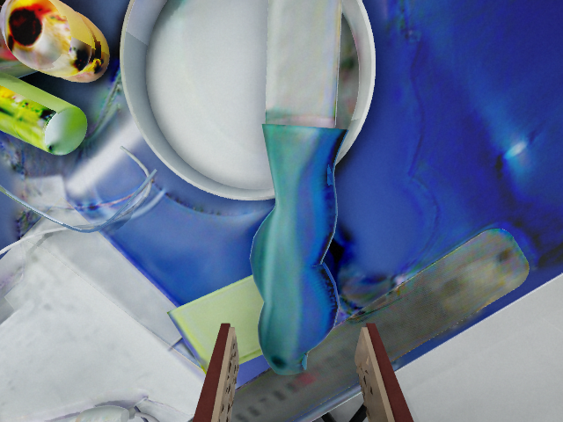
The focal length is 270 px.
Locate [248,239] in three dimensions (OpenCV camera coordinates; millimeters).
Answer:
(-18, 15, 146)

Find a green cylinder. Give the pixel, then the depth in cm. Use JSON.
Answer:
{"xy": [44, 109], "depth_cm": 11.1}

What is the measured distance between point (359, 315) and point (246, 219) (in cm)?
8.4

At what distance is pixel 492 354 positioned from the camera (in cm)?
104.7

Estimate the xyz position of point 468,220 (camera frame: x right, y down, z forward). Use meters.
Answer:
(0.097, 0.005, 0.141)

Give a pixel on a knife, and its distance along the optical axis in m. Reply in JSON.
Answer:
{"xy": [316, 29], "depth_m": 0.097}

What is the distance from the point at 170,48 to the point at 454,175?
0.484ft

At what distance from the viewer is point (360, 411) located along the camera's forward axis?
1011mm

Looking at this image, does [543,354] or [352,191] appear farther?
[543,354]

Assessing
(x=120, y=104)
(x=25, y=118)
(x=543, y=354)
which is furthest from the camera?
(x=543, y=354)

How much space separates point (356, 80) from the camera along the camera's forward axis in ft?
0.405

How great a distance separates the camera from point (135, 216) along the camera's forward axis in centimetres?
14.4

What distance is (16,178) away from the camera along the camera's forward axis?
0.461 feet

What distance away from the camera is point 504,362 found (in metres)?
1.054

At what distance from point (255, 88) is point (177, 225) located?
8.0 centimetres

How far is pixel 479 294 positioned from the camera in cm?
15.0

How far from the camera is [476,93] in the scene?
0.414 feet

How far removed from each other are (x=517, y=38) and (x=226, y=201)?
15.4cm

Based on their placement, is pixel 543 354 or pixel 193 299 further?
pixel 543 354
